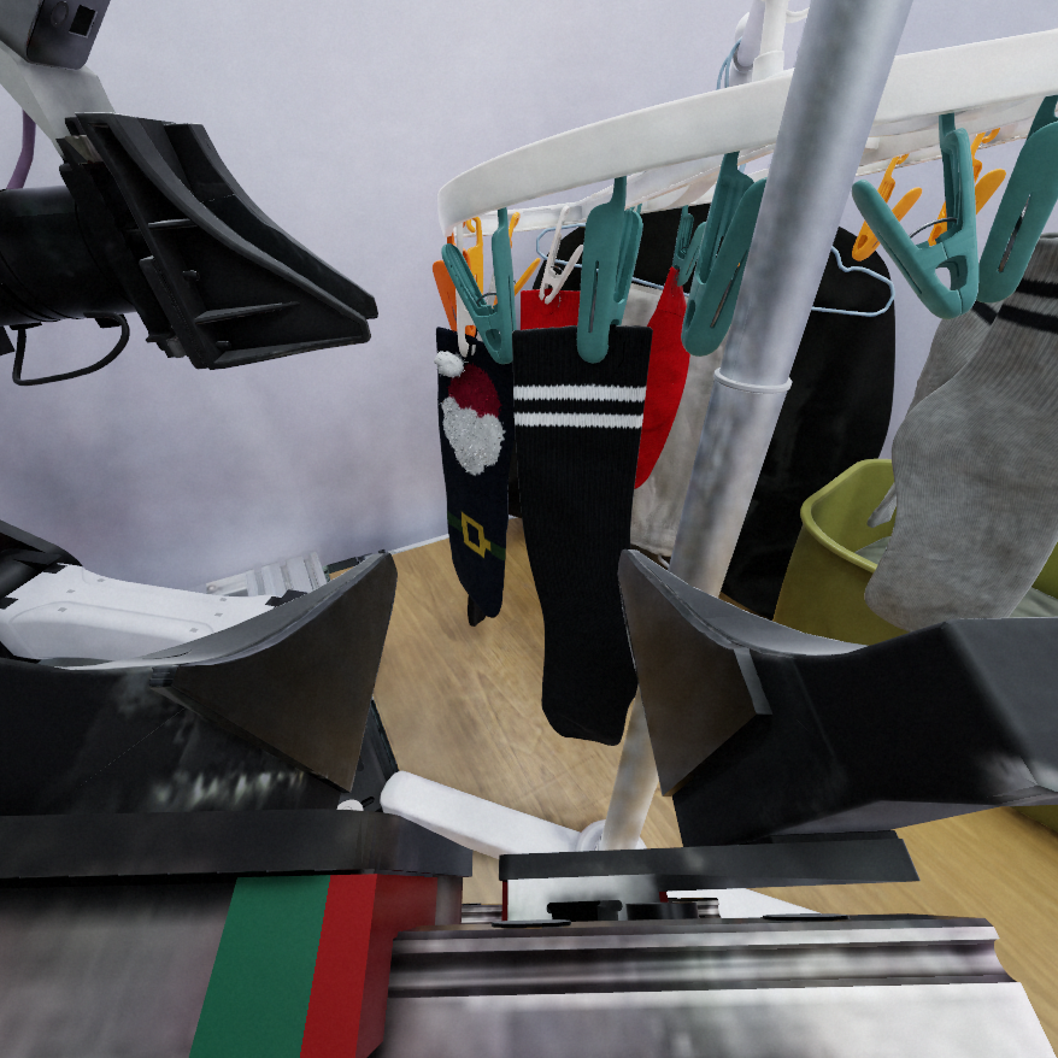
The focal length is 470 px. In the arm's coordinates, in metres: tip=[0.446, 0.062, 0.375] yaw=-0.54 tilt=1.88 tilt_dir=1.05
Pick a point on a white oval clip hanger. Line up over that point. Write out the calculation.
White oval clip hanger: pixel (671, 158)
Where the gripper would land: (505, 922)
Gap right in the picture ≈ 0.053 m
Gap up in the picture ≈ 0.081 m
Picture right, in the arm's axes = (cos(yaw), sin(yaw)) = (cos(-0.54), sin(-0.54)) = (0.858, -0.514)
Picture up, in the arm's axes = (-sin(yaw), cos(yaw)) = (0.514, 0.858)
Move = gap right * picture right + gap up * picture up = 0.053 * (0.858, -0.514) + 0.081 * (0.514, 0.858) = (0.087, 0.042) m
Goal = tip + move = (0.446, 0.062) + (0.087, 0.042) = (0.533, 0.104) m
Length of the move = sqrt(0.087^2 + 0.042^2) = 0.097 m
Lined up before the move (within 0.02 m)? 0.097 >= 0.02, so no
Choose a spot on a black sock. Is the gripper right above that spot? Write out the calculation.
Black sock: pixel (593, 459)
Where the gripper would land: (505, 922)
Gap right in the picture ≈ 0.042 m
Gap up in the picture ≈ 0.101 m
Picture right, in the arm's axes = (cos(yaw), sin(yaw)) = (cos(-0.54), sin(-0.54)) = (0.858, -0.514)
Picture up, in the arm's axes = (-sin(yaw), cos(yaw)) = (0.514, 0.858)
Move = gap right * picture right + gap up * picture up = 0.042 * (0.858, -0.514) + 0.101 * (0.514, 0.858) = (0.088, 0.065) m
Goal = tip + move = (0.446, 0.062) + (0.088, 0.065) = (0.534, 0.127) m
Length of the move = sqrt(0.088^2 + 0.065^2) = 0.109 m
Lined up (within 0.02 m)? 0.109 >= 0.02, so no
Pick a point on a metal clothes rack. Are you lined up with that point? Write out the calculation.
Metal clothes rack: pixel (856, 42)
Where the gripper would land: (505, 922)
Gap right in the picture ≈ 0.073 m
Gap up in the picture ≈ 0.019 m
Picture right, in the arm's axes = (cos(yaw), sin(yaw)) = (cos(-0.54), sin(-0.54)) = (0.858, -0.514)
Picture up, in the arm's axes = (-sin(yaw), cos(yaw)) = (0.514, 0.858)
Move = gap right * picture right + gap up * picture up = 0.073 * (0.858, -0.514) + 0.019 * (0.514, 0.858) = (0.072, -0.021) m
Goal = tip + move = (0.446, 0.062) + (0.072, -0.021) = (0.518, 0.041) m
Length of the move = sqrt(0.072^2 + (-0.021)^2) = 0.075 m
Lined up (within 0.02 m)? 0.075 >= 0.02, so no
